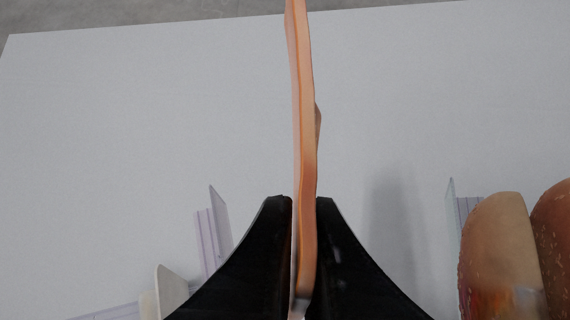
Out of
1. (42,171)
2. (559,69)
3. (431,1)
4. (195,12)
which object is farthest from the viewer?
(195,12)

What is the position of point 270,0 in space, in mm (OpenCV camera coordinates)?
(-39, -437, 1384)

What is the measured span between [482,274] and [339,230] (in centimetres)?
10.1

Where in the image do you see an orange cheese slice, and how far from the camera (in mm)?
(303, 275), 90 mm

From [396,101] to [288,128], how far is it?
7.0 centimetres

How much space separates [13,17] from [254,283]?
5.694ft

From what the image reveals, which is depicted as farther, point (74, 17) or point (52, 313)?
point (74, 17)

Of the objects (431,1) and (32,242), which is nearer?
(32,242)

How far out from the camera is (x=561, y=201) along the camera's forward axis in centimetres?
19.8

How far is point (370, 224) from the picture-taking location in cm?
28.6

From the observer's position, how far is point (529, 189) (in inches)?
10.99

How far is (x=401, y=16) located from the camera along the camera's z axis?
34.6 centimetres

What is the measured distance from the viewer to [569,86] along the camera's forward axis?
30.1 cm

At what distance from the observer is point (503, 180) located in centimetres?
28.4

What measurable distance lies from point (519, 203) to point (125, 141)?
25.0 cm

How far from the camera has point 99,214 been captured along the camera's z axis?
321mm

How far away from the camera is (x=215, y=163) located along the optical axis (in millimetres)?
322

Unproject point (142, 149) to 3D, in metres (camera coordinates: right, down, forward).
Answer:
(-0.095, -0.007, 0.336)
